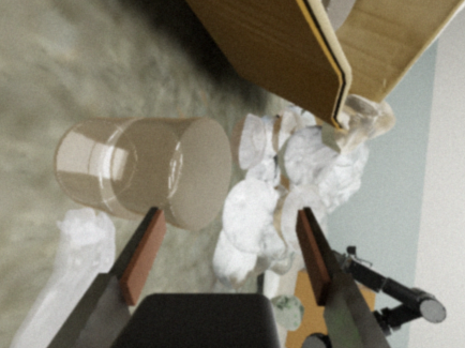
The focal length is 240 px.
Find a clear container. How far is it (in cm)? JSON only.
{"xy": [86, 175], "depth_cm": 18.2}
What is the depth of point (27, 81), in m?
0.177
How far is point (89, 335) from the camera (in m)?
0.072
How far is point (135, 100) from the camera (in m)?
0.268
